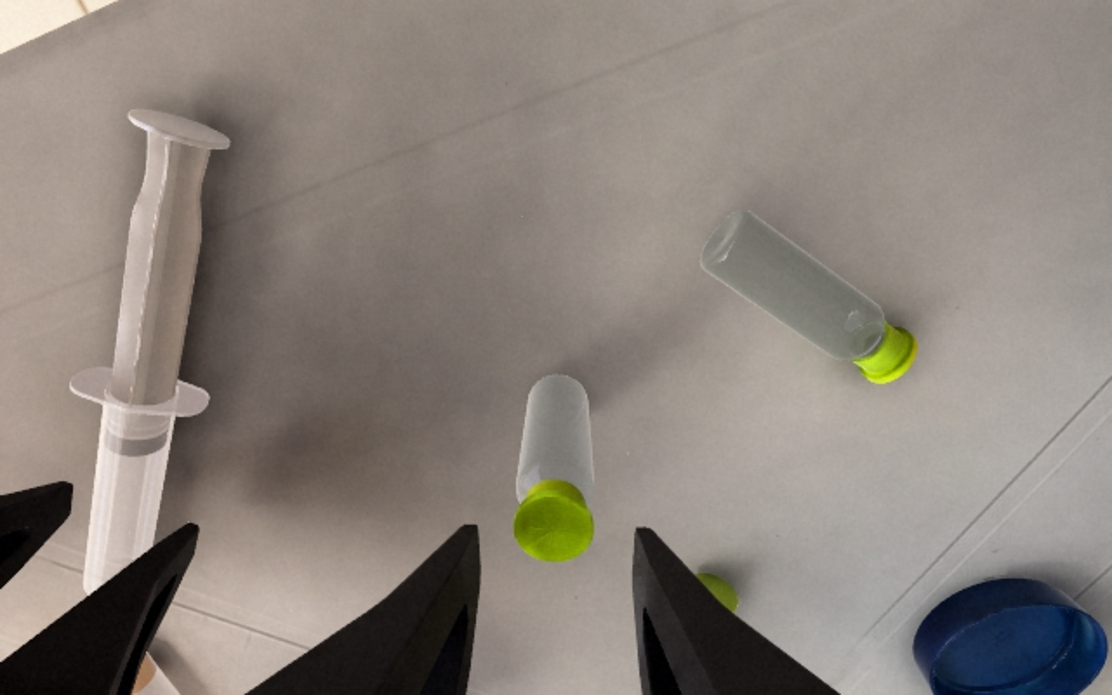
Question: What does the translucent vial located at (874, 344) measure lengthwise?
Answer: 61 mm

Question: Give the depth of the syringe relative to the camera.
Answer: 165 mm

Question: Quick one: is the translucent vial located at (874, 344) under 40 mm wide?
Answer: Yep

